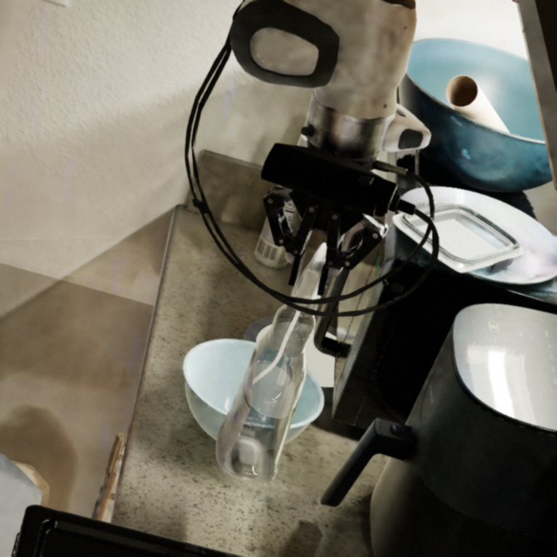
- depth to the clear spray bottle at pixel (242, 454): 1.94 meters
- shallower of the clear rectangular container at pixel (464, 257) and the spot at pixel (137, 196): The clear rectangular container at pixel (464, 257)
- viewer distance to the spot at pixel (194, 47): 2.56 meters
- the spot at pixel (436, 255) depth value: 1.73 meters
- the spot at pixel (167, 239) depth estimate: 2.62 meters
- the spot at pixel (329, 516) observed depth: 2.13 meters
